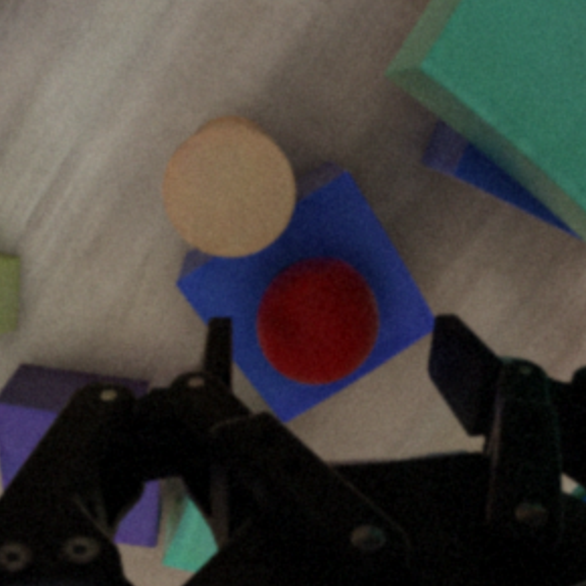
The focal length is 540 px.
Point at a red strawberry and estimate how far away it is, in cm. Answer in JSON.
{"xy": [300, 314], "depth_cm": 16.6}
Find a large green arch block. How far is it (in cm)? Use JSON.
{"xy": [510, 100], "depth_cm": 14.5}
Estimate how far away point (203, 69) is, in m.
0.21
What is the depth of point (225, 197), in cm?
15.0
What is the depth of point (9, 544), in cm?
6.3
